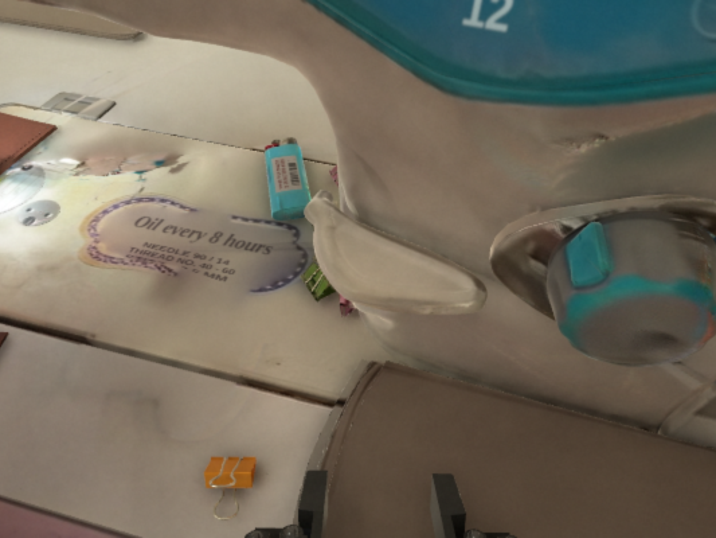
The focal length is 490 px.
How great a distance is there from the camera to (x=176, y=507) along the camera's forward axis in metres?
0.199

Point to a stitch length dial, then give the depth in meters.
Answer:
(648, 288), 0.123 meters

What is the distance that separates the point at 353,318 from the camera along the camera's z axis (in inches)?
10.40

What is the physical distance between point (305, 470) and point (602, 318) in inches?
5.47

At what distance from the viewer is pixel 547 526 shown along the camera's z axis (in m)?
0.193

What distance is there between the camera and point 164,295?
0.269 m

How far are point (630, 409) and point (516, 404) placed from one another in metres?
0.051

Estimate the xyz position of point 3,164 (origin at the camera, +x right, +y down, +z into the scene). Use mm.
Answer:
(-238, -70, 332)

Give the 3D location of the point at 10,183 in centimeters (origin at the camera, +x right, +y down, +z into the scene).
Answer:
(-23.0, -5.6, 32.7)

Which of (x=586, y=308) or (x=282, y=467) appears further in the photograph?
(x=282, y=467)

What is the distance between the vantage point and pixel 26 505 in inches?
7.80

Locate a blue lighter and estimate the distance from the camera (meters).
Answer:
(280, 172), 0.328 meters

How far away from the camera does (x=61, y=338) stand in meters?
0.258

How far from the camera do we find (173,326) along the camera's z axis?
256 millimetres

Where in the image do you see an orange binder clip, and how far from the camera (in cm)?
[243, 471], 20.1 cm

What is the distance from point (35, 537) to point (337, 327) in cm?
15.2

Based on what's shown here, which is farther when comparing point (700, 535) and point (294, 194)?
point (294, 194)

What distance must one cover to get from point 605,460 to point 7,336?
291 millimetres

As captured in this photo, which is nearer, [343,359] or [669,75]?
[669,75]

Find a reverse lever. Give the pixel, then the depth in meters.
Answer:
(371, 256), 0.166 meters

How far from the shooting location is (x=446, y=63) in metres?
0.115
